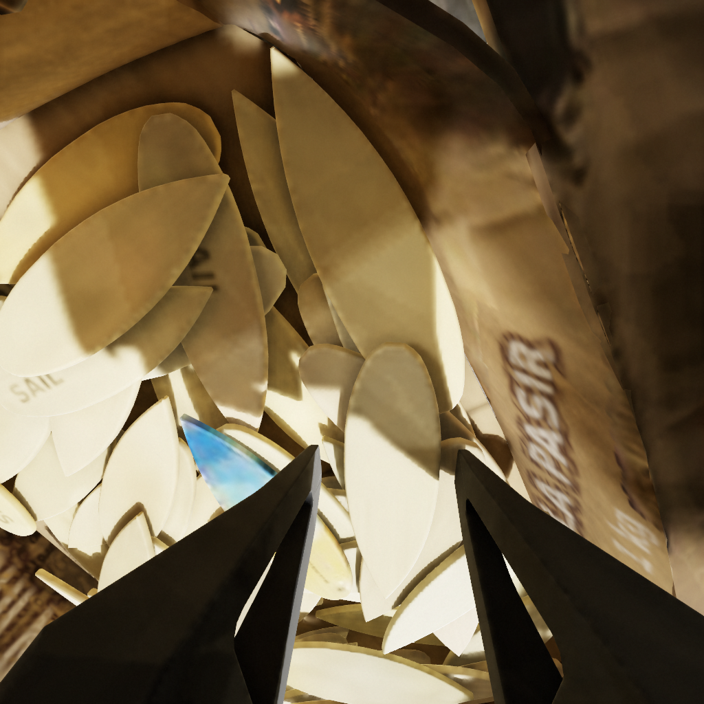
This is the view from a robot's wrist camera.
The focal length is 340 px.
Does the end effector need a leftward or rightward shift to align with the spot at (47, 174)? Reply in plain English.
Relative to the gripper, the spot at (47, 174) is on the left.
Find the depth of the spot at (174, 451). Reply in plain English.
The photo places the spot at (174, 451) at a depth of 13.8 centimeters.
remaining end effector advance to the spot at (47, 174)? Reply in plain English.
In the gripper's forward direction, the gap from the tips to the spot at (47, 174) measures 2.3 centimeters.
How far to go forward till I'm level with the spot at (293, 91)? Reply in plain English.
Projected onto the approach axis, the distance from the fingertips to the spot at (293, 91) comes to 1.3 centimeters.
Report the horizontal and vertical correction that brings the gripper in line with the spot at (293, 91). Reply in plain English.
Aligning the claw with the spot at (293, 91) in the gripper's own frame takes 2.7 centimeters left and 10.3 centimeters up.
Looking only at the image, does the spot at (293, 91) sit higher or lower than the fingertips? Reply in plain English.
The spot at (293, 91) is higher in the image.
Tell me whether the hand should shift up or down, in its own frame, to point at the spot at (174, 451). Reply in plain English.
To aim directly at the spot at (174, 451), the end effector must shift, in its own frame, down.
